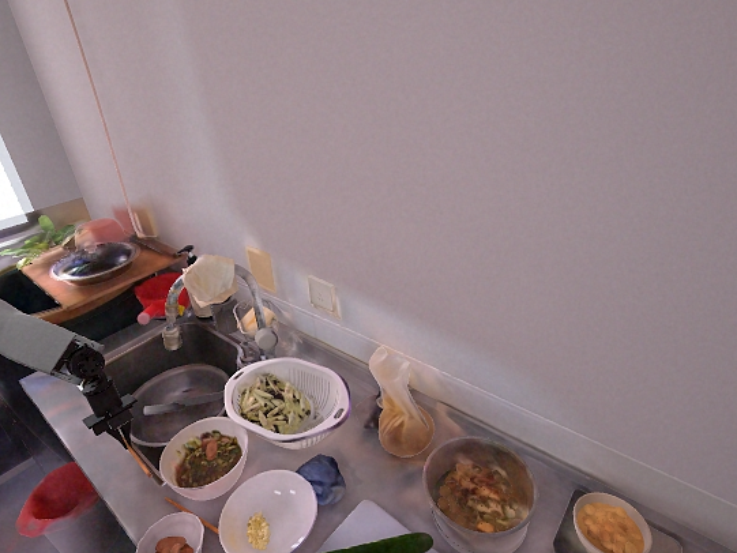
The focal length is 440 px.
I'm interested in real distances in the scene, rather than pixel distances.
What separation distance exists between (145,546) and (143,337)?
78.8cm

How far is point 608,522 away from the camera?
730 mm

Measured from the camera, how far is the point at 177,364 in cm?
153.6

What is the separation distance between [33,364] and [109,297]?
603mm

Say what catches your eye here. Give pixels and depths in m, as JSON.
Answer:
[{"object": "cream cloth", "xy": [203, 274], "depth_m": 0.997}, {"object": "bag", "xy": [417, 432], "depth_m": 0.943}, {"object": "white colander", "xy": [309, 412], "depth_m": 1.073}]

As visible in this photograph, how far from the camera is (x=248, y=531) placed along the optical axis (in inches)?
33.05

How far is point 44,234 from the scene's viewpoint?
1704mm

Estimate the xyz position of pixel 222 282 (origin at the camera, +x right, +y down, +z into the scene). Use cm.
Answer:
(-34.4, 1.4, 102.1)

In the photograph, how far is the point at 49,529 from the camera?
143.7 centimetres

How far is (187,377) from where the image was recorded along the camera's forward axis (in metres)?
1.478

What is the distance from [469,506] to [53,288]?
1.442m

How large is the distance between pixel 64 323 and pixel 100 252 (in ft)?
0.871

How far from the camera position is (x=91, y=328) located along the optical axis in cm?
141.7

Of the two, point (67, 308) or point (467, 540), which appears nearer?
point (467, 540)

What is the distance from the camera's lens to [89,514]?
151.6 centimetres

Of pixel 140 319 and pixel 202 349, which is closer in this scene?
pixel 140 319

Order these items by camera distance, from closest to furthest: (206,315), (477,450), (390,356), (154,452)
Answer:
1. (477,450)
2. (390,356)
3. (154,452)
4. (206,315)

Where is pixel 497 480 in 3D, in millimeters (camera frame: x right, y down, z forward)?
(249, 393, 871)
